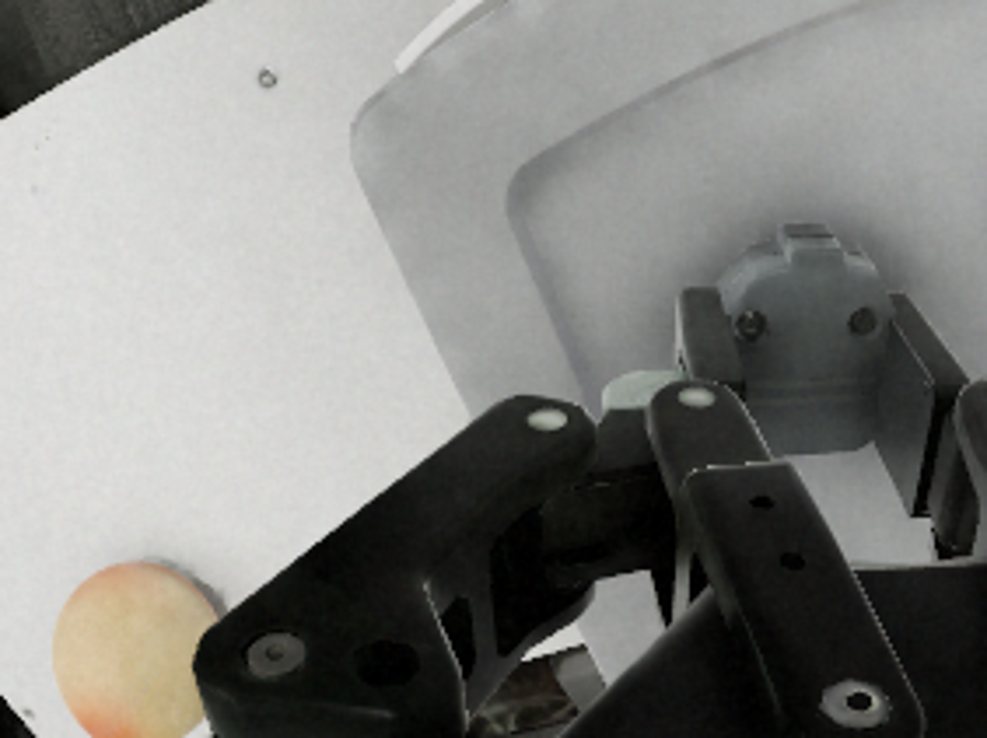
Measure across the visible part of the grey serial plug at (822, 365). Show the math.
True size ~ 3.9 cm
Edges: (786, 224), (844, 450)
Size in pixels = sqrt((844 - 786)**2 + (450 - 224)**2) = 233 px
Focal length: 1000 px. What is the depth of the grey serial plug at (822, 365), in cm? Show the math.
Distance = focal length * true size / size in pixels = 1000 * 3.9 / 233 = 16.7 cm
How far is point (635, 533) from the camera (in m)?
0.119
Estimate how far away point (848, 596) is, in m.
0.081
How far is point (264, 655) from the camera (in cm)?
7.5
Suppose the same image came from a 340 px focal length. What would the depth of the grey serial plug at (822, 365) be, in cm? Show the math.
Distance = focal length * true size / size in pixels = 340 * 3.9 / 233 = 5.7 cm
